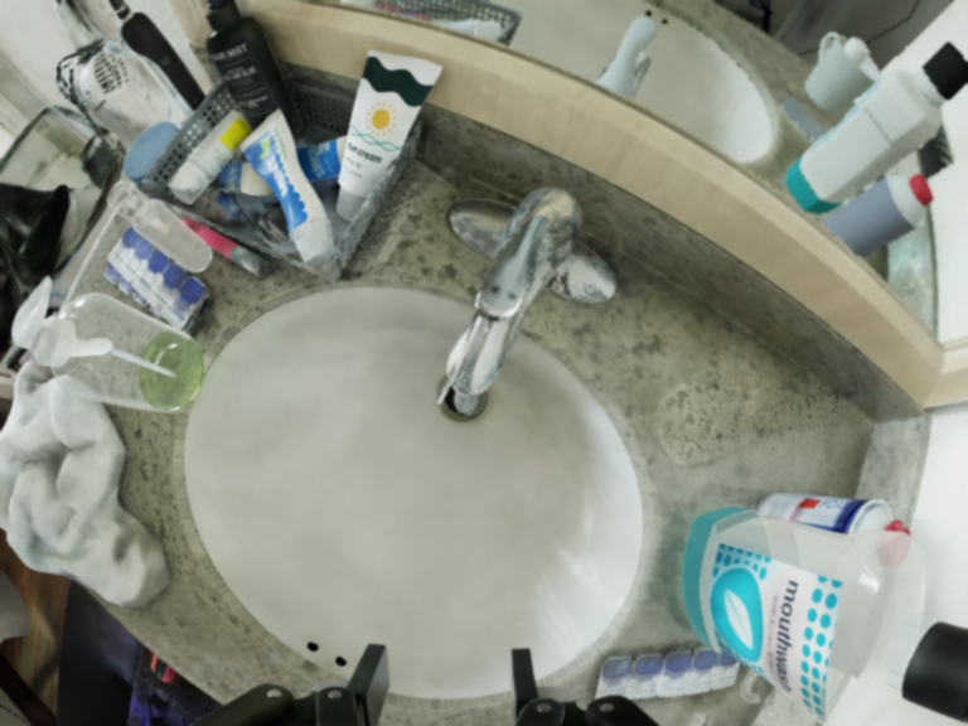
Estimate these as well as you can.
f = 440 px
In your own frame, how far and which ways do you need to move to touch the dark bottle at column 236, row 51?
Left by 187 mm; up by 385 mm; forward by 53 mm.
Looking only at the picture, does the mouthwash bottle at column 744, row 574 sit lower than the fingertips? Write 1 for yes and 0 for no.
0.
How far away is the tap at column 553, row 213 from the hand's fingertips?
238 mm.
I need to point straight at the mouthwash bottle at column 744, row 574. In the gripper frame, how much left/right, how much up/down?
Right by 190 mm; down by 10 mm.
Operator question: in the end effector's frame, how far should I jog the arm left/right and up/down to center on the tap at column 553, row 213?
Right by 55 mm; up by 221 mm.
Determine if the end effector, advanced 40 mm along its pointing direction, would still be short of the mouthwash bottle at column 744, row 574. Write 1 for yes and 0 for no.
1
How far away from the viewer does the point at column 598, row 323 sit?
357 mm.
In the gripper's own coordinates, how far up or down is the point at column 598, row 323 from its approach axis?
Up by 182 mm.
